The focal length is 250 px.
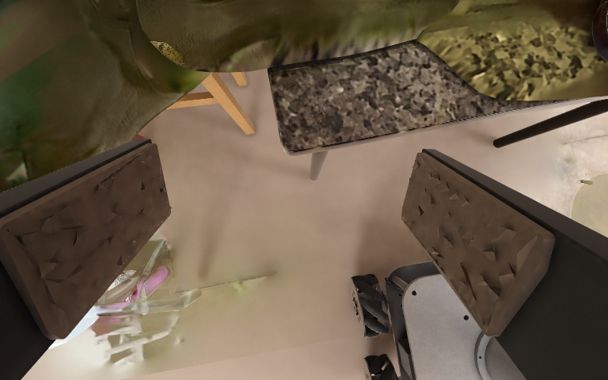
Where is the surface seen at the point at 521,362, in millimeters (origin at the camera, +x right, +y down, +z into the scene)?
(39, 31, 45)

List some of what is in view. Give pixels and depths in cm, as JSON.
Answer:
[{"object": "wooden chair", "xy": [193, 100], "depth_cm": 68.3}]

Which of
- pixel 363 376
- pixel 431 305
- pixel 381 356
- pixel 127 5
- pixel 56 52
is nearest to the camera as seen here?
pixel 127 5

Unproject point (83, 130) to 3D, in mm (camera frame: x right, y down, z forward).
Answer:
(-282, -76, 321)

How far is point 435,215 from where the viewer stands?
0.223 feet

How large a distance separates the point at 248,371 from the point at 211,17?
106.1 centimetres

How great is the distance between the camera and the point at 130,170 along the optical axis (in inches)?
2.45

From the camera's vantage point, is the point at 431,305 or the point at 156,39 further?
the point at 431,305

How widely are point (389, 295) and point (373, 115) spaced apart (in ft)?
2.274

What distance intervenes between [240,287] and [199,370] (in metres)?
0.322

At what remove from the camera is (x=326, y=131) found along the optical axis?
22.7 centimetres

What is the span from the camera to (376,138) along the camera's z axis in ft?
0.766

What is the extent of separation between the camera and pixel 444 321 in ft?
2.057

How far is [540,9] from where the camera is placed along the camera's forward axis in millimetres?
226

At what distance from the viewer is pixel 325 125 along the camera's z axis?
228mm

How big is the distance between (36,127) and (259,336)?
868 millimetres

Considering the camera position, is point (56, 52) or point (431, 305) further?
point (431, 305)

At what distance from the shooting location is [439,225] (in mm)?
66
